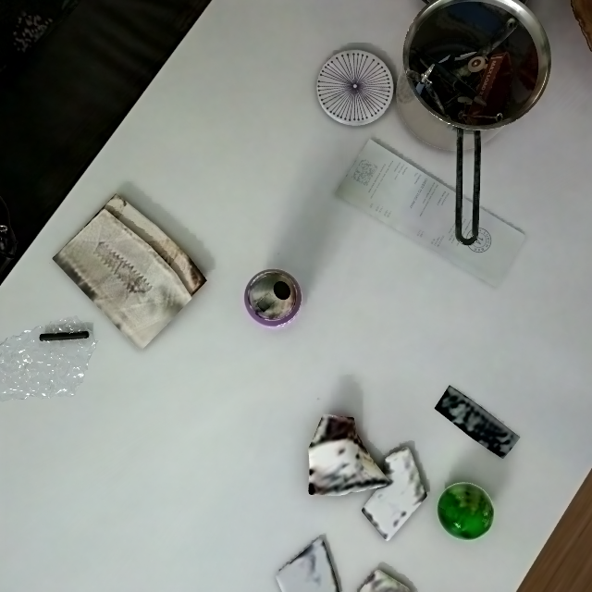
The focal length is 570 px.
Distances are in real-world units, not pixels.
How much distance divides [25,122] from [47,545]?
2.245ft

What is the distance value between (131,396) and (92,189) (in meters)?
0.278

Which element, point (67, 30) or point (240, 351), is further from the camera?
point (67, 30)

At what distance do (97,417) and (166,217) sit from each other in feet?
0.894

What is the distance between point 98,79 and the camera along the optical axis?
985 mm

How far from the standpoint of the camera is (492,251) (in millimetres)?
748

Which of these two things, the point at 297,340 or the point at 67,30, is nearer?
the point at 297,340

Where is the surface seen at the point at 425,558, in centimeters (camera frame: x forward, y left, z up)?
(71.4, -16.2, -33.0)

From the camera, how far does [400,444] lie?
0.726 meters

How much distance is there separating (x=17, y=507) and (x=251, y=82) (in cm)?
62.8

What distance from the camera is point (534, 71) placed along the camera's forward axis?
0.690m

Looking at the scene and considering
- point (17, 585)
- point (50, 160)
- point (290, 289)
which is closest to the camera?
point (290, 289)

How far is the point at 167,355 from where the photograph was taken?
2.407 ft

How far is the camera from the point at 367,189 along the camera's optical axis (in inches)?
29.69

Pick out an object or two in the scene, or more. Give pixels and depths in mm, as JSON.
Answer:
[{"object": "white round disc", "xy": [363, 98], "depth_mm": 758}, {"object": "clear crinkled sheet", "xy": [34, 361], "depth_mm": 723}, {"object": "purple soda can", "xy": [277, 291], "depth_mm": 624}, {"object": "small flat white slab", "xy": [409, 487], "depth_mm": 713}, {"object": "red wagon", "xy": [496, 84], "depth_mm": 747}, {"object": "till receipt", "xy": [434, 205], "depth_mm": 753}]

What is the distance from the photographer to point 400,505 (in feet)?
2.333

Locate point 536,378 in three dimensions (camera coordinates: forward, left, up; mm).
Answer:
(735, -311, -107)

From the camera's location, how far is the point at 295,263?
2.448ft
